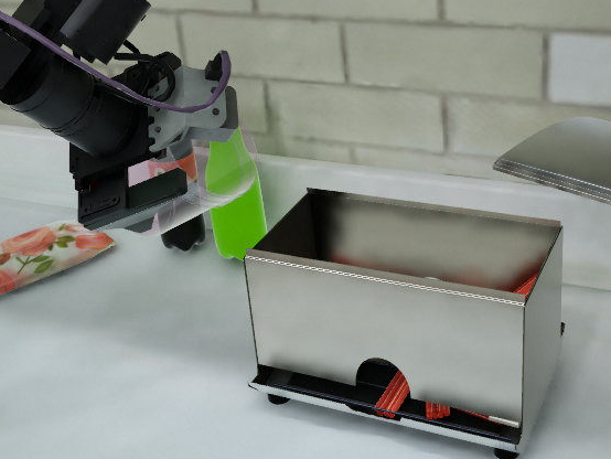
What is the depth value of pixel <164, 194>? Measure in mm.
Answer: 762 millimeters
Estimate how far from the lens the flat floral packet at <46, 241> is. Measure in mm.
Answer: 1127 millimeters
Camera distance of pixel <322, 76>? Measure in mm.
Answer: 1018 millimeters
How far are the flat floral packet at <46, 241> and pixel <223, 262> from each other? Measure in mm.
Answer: 219 millimeters
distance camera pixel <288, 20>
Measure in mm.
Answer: 1003 millimeters
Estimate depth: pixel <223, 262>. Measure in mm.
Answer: 1088 millimeters
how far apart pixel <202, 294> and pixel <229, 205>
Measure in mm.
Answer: 101 millimeters
